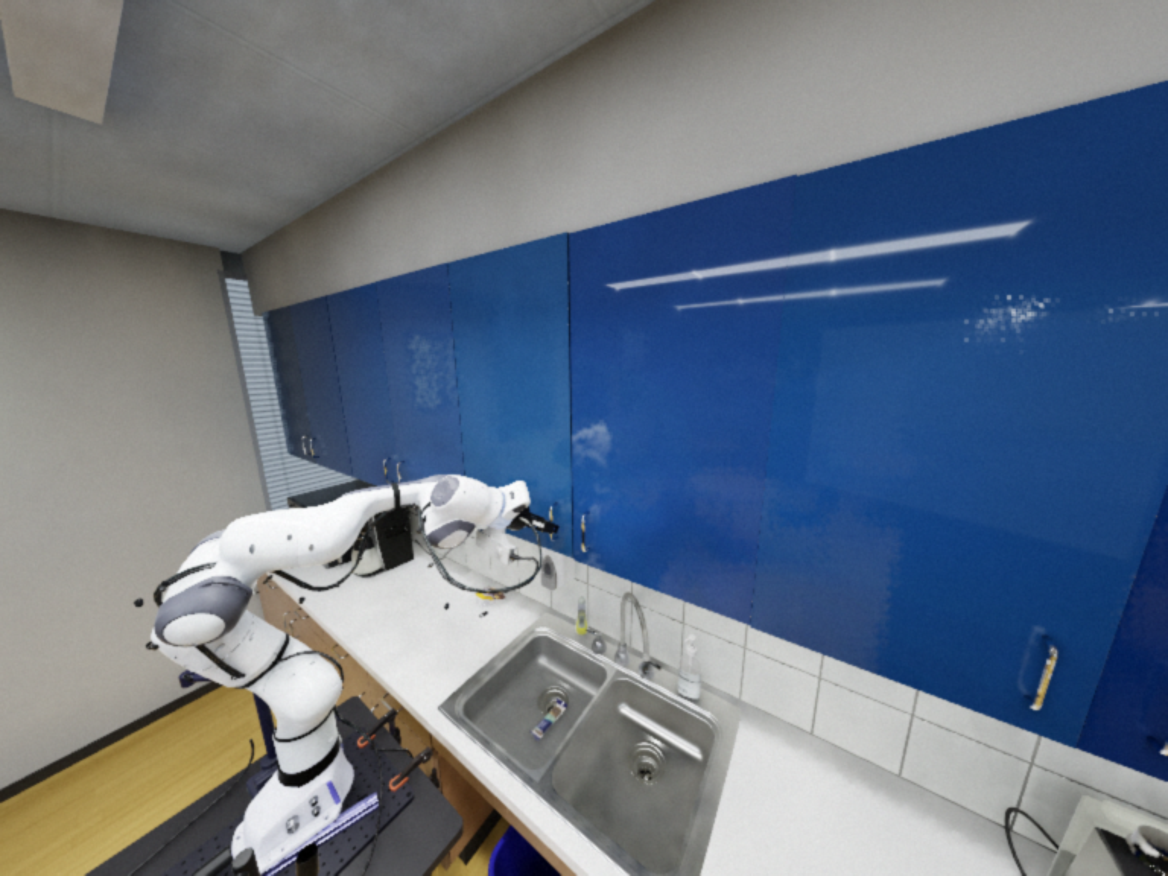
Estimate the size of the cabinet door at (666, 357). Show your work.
Actual size ≈ 83.2 cm
Opposite edges: (643, 586), (682, 204)
Size in pixels = √((682 - 643)² + (586 - 204)²) = 384 px
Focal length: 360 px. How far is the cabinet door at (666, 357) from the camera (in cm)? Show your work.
Distance = focal length × actual size / size in pixels = 360 × 83.2 / 384 = 78.0 cm
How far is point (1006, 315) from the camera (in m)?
0.474
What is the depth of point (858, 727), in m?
1.001
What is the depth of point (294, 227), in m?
1.662
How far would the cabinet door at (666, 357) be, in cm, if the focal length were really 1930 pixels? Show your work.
Distance = focal length × actual size / size in pixels = 1930 × 83.2 / 384 = 418.2 cm
